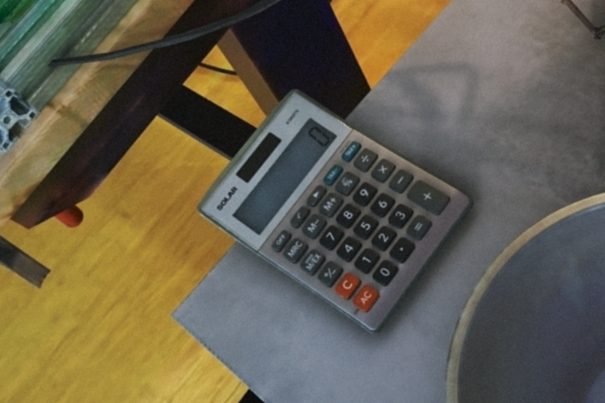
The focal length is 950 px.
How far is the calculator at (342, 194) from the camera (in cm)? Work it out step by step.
Physical span ≈ 10.2 cm
Edge pixels: (287, 274), (379, 141)
Span in the image = √((379 − 287)² + (274 − 141)²) = 162 px
Depth = focal length × physical span ÷ span in the image = 950 × 10.2 ÷ 162 = 59.8 cm
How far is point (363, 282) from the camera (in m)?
0.559
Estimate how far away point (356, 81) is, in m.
0.988
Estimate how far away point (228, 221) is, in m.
0.593
